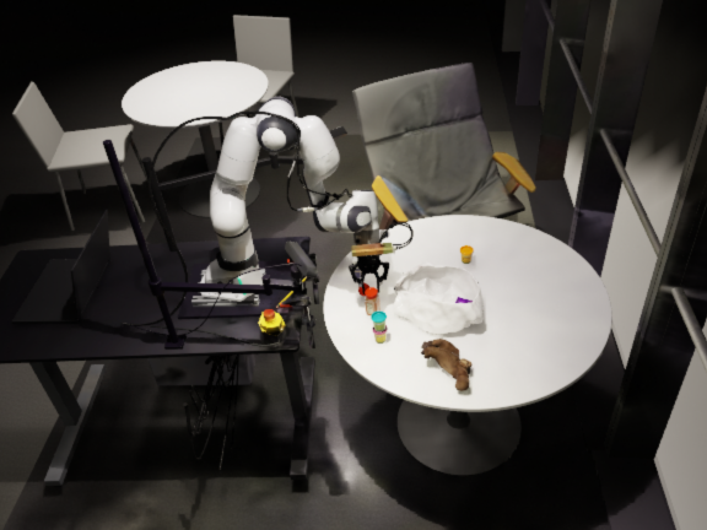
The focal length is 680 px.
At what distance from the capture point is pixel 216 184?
7.020 ft

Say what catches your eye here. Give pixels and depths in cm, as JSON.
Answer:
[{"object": "laptop", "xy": [57, 286], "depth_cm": 249.0}, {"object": "brown toy animal", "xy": [451, 360], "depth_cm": 213.2}, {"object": "white bag", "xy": [427, 308], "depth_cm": 229.3}, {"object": "armchair", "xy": [433, 119], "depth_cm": 348.4}]

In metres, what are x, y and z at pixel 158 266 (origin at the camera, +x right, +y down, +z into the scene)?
(-0.731, 0.007, 2.564)

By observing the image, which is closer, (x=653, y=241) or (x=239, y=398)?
(x=653, y=241)

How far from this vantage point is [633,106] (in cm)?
285.2

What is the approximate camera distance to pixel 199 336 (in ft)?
7.414

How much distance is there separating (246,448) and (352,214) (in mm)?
1258

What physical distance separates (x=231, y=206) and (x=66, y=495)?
1508 millimetres

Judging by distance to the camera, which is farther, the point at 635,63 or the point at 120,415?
the point at 120,415

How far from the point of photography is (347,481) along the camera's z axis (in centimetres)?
271.5

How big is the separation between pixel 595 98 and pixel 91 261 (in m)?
2.112

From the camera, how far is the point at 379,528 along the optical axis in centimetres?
255.4

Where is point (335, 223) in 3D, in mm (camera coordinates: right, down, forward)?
(-57, -132, 2185)

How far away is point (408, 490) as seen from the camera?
105.11 inches

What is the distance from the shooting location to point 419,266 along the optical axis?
2442 mm

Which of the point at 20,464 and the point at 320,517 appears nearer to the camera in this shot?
the point at 320,517

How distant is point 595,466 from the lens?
2.683 metres

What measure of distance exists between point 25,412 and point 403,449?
171.5 centimetres
